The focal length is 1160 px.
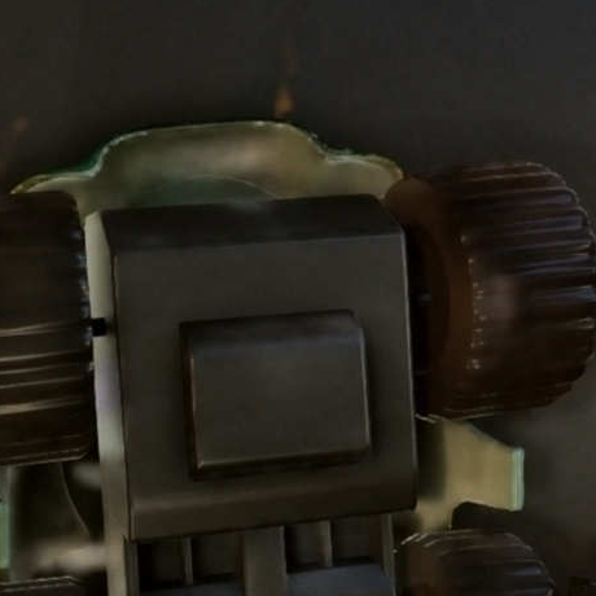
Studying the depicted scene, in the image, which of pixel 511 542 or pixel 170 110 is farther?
pixel 170 110

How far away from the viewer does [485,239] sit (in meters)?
0.115

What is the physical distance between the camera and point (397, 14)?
164 millimetres

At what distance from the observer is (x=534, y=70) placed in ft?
0.556

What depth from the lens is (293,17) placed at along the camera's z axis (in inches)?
6.30

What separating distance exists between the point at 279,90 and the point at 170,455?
0.065 metres

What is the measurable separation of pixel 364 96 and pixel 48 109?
44 mm

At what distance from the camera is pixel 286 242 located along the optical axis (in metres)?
0.116

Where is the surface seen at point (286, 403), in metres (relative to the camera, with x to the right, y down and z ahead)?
(-0.001, 0.010, 0.113)

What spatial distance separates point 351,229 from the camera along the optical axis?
118mm

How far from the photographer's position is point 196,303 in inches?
4.47

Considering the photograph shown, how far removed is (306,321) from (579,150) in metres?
0.074

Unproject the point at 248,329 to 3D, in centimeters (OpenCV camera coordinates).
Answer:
(-0.5, 0.3, 11.3)

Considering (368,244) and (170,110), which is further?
(170,110)

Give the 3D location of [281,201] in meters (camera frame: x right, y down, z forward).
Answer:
(-0.002, -0.010, 0.123)

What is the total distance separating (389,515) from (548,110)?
0.237 feet

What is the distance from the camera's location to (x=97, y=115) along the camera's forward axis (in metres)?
0.154

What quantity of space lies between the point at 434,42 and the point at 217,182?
0.045 meters

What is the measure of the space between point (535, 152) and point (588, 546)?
0.195 ft

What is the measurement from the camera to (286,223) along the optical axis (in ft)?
0.388
